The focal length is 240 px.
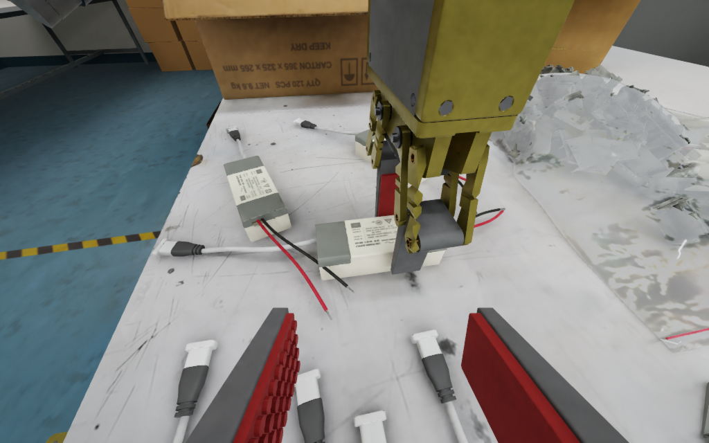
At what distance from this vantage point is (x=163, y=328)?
0.172 metres

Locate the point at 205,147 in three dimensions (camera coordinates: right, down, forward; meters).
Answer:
(-0.217, -0.109, 0.352)

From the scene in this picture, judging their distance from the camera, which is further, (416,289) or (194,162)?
(194,162)

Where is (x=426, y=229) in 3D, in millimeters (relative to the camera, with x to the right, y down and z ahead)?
(37, 4, 126)

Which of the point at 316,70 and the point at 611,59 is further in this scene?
the point at 611,59

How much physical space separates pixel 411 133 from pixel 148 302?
0.225m

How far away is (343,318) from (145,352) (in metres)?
0.133

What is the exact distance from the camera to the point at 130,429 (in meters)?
0.134

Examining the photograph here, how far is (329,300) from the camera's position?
0.614 ft

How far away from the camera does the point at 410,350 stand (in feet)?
0.532

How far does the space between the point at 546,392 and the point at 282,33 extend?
547mm

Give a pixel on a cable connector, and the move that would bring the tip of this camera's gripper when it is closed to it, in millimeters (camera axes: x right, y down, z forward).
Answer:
(199, 358), offset (-106, 48, 73)

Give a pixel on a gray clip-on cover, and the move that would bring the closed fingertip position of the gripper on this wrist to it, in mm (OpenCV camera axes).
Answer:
(259, 210), offset (-94, -48, 138)

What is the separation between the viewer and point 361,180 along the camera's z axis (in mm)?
295

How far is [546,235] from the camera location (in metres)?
0.233

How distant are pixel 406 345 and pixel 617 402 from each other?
125 mm

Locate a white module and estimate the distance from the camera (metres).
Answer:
(248, 190), 0.237 metres

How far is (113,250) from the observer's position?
3.919 ft

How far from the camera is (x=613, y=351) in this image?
0.530 ft

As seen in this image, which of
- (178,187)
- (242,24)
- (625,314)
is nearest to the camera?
(625,314)
